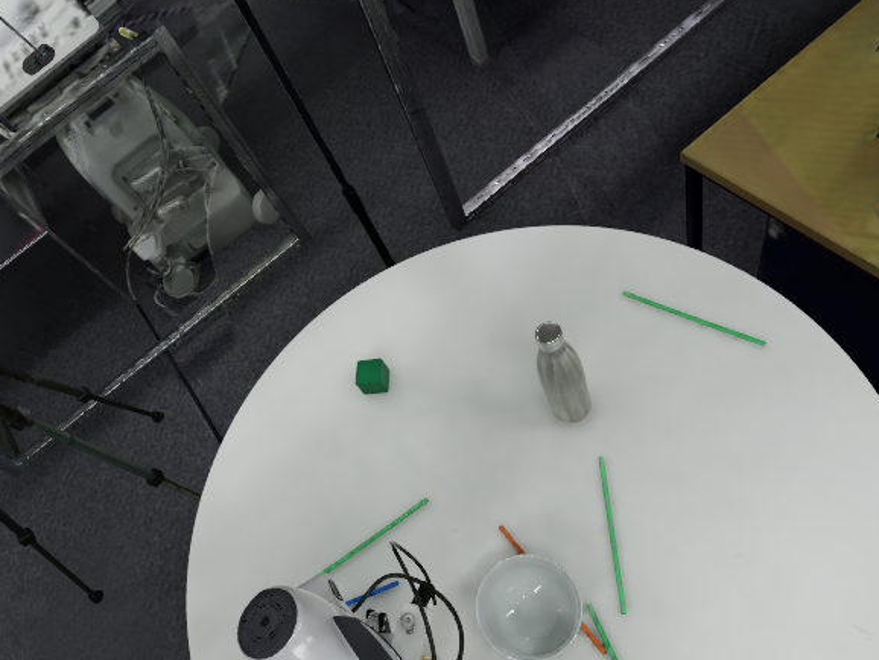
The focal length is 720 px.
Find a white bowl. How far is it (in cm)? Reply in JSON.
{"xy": [516, 602], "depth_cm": 111.6}
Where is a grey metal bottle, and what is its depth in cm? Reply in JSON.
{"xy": [560, 388], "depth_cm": 109.6}
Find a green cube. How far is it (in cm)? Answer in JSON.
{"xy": [371, 382], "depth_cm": 133.0}
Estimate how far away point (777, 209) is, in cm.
125.8
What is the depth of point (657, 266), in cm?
128.9
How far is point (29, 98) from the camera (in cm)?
205.9
